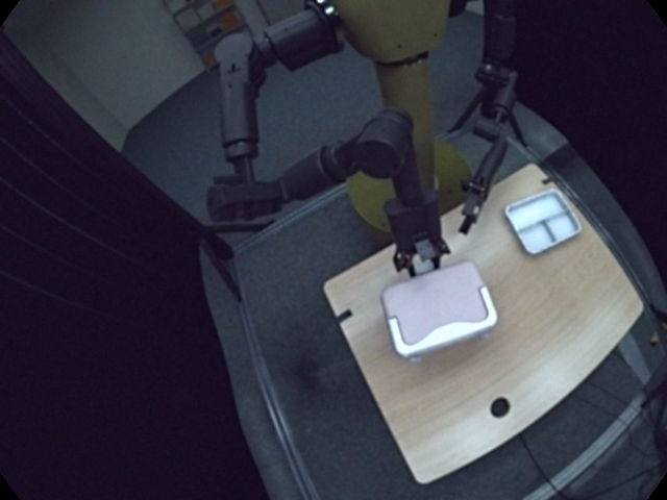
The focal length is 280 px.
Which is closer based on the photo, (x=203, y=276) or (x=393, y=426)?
(x=393, y=426)

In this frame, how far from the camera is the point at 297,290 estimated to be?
1.488m

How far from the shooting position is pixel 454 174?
1097 millimetres

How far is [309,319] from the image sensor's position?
4.574 ft

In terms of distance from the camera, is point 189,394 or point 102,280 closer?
point 102,280

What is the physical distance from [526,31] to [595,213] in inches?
50.42

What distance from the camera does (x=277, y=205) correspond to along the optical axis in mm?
505

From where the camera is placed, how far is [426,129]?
0.781m

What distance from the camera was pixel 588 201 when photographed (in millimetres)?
1150

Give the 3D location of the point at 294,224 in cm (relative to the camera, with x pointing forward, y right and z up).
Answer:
(169.2, -24.2, 15.8)

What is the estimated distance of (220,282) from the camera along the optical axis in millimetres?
1674

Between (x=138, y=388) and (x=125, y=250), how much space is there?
0.738 meters

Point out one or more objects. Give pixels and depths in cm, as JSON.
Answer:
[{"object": "white divided container", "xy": [527, 219], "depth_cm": 65.2}]

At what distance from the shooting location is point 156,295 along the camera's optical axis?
1253 millimetres

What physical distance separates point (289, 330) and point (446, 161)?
114.0 cm

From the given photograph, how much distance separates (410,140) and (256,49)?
0.411 meters

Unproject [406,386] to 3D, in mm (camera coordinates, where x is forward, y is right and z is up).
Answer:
(579, 172, -322)

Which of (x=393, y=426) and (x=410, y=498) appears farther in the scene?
(x=410, y=498)
